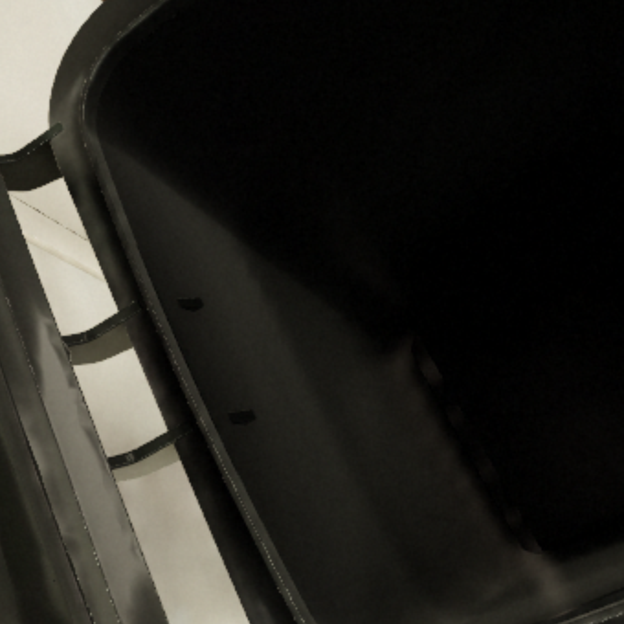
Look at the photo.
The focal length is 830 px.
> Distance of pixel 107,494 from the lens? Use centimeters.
I'd say 37.8 cm.
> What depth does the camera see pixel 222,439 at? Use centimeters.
44.2 cm or so.
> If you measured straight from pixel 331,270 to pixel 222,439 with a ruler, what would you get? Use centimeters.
Around 52.4 cm.
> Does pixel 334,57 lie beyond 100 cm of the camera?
No.
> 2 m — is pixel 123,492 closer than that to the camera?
Yes.
